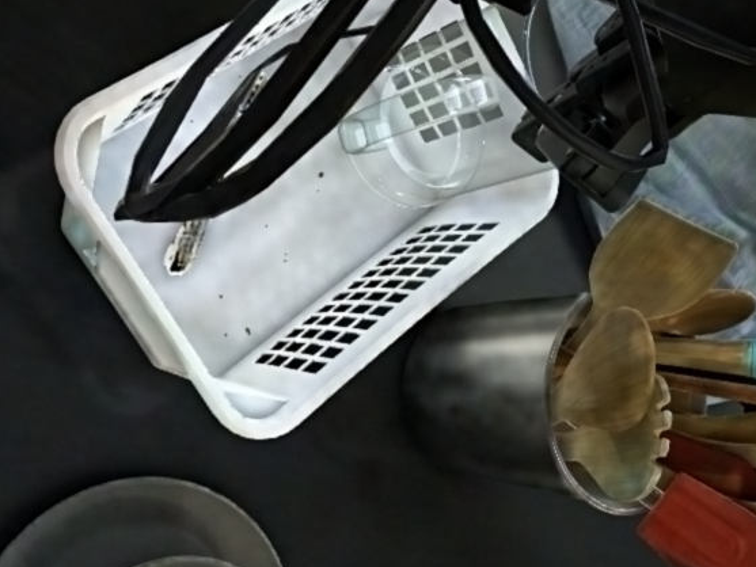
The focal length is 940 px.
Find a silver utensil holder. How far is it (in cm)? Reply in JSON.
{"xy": [471, 380], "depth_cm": 60.8}
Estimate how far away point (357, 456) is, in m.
0.662
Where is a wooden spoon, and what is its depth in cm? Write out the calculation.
Position in the image: (610, 350)
Edges: (598, 428), (609, 312)
Size in the image = √((609 - 598)² + (428 - 312)²) = 117 px
Physical size ≈ 6.0 cm
Distance from the camera = focal length · physical size / size in the image = 940 · 6.0 / 117 = 48.2 cm
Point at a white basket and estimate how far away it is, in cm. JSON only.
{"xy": [307, 232], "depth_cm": 63.8}
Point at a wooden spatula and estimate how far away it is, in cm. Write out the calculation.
Position in the image: (639, 246)
Edges: (590, 265), (681, 310)
Size in the image = √((681 - 590)² + (310 - 265)²) = 102 px
Physical size ≈ 5.4 cm
Distance from the camera = focal length · physical size / size in the image = 940 · 5.4 / 102 = 49.8 cm
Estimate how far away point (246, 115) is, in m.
0.140
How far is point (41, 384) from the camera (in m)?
0.551
